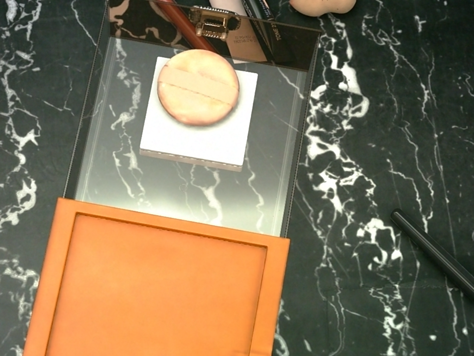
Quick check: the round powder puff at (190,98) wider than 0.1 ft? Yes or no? Yes
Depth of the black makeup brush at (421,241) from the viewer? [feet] ~5 ft
